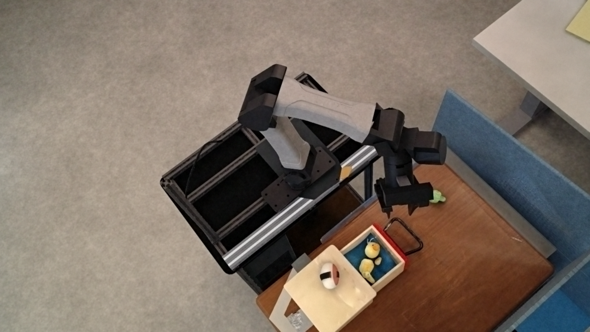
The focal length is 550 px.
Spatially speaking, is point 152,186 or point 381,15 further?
point 381,15

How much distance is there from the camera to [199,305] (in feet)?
6.579

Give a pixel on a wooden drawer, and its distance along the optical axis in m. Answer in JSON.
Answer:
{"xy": [386, 240], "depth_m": 1.255}

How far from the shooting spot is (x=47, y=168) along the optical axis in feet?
7.612

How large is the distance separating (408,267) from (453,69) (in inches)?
48.19

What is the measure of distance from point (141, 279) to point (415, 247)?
46.11 inches

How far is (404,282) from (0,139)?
195.4 centimetres

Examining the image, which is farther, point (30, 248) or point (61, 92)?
point (61, 92)

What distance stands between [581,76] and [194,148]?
1.454 metres

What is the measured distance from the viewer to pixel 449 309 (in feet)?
4.134

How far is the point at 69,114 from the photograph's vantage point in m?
2.420

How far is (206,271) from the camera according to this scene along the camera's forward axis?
2054 millimetres

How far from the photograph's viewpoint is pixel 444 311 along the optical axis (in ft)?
4.134

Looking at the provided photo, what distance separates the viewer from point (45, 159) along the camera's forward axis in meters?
2.341

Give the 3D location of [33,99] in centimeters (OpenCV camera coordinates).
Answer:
(-118.0, -30.1, 247.8)

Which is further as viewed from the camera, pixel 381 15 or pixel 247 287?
pixel 381 15

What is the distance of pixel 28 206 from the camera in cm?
225.9

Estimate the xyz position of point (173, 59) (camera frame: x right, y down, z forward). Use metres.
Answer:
(-0.548, -0.481, 2.474)

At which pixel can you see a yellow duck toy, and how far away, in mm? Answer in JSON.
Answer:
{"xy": [364, 265], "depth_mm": 1249}

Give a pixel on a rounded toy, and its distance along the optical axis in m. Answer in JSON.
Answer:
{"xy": [330, 282], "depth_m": 1.186}
